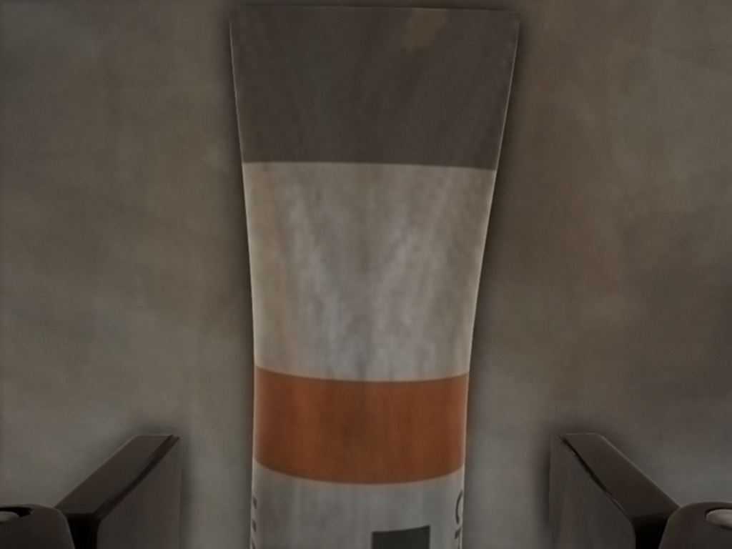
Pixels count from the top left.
To line up with the spot at pixel <14, 169>, the gripper must shift left.
The TCP reaches the spot at pixel <27, 286> after a tool-frame translation of 5.5 centimeters to the left, 3.1 centimeters up and 0.9 centimeters forward.
The forward offset of the spot at pixel <14, 169> from the gripper's fingertips along the gripper's axis is 0.9 centimeters.
Right now, the spot at pixel <118, 71> is 7.6 centimeters from the gripper tips.
In image space, the end effector points at the spot at pixel <14, 169> after moving up.
